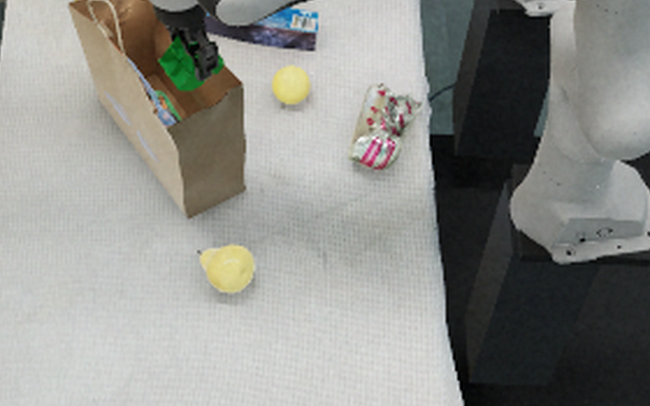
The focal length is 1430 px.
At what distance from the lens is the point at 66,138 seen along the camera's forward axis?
2309 mm

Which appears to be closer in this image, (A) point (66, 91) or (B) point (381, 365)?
(B) point (381, 365)

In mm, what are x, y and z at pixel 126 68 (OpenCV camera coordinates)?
(-290, -197, 2076)

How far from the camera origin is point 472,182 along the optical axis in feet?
9.903

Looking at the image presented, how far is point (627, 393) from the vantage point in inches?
108.89

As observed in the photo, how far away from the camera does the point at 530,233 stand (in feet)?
7.331

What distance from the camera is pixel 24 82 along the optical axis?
236.8cm

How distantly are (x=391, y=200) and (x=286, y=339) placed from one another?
0.999ft

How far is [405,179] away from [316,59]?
0.282 metres

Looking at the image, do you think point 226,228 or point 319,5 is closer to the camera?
point 226,228

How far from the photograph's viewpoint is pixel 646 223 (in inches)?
89.14

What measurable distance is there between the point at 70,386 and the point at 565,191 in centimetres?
77.8

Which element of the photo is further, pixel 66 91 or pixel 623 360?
pixel 623 360

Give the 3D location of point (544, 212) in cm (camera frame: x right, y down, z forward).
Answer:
(32.8, 1.4, 219.0)

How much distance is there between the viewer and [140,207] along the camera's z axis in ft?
7.357

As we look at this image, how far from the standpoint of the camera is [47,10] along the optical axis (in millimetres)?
2461

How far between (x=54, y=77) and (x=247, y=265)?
519 mm

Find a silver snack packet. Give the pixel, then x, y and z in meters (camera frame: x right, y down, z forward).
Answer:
(370, 145), at (0.071, -0.091, 2.267)

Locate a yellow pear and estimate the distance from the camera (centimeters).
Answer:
[224, 272], 211.0 centimeters
